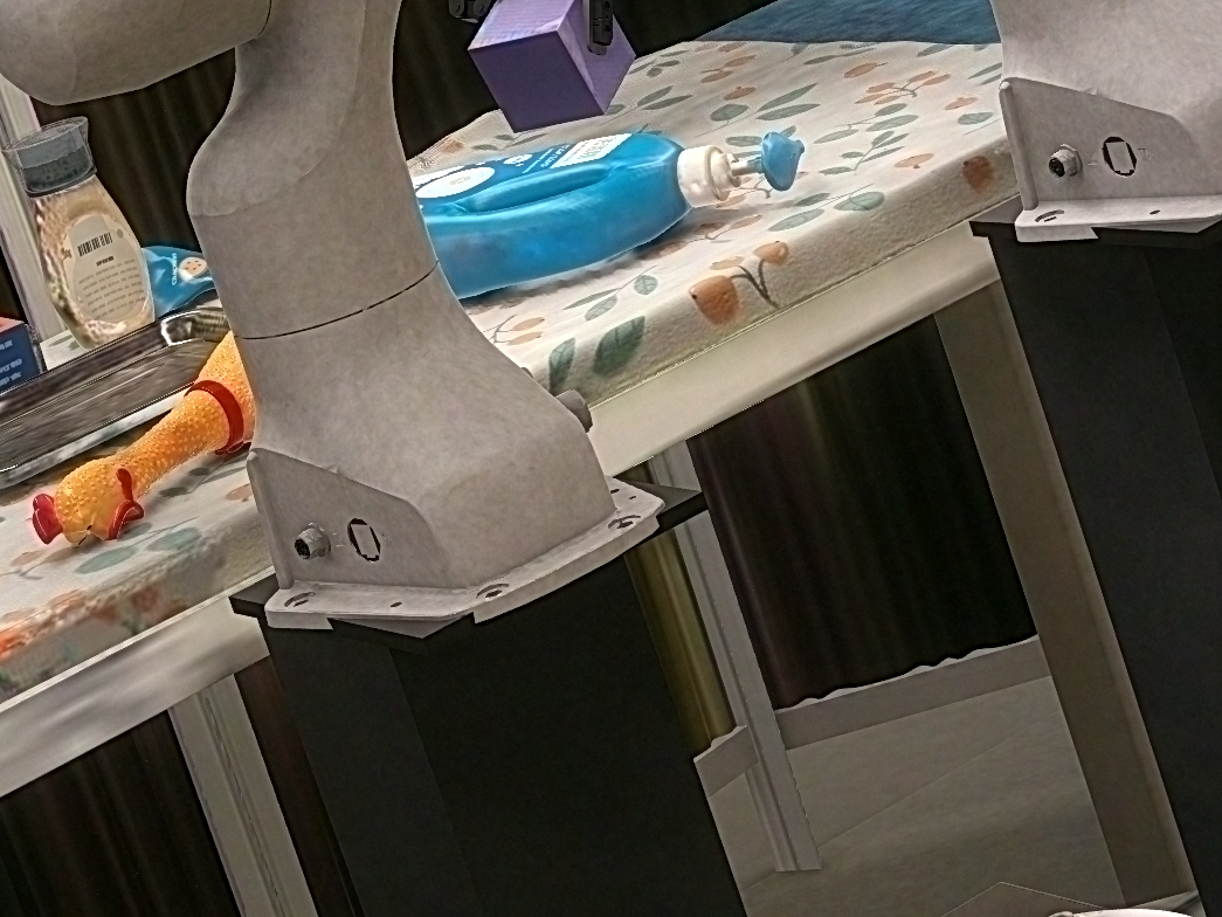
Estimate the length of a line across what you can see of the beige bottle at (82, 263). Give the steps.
Real size ~ 6.9 cm
Edges: (44, 278), (138, 242)
Size in the image = sqrt((138 - 44)**2 + (278 - 242)**2) = 101 px
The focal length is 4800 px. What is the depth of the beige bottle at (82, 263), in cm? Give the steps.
Depth = focal length * real size / size in the image = 4800 * 6.9 / 101 = 327.9 cm
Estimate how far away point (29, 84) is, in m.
2.317
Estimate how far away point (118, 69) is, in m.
2.311
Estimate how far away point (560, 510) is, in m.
2.328
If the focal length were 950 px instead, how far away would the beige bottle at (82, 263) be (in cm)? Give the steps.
Depth = focal length * real size / size in the image = 950 * 6.9 / 101 = 64.9 cm
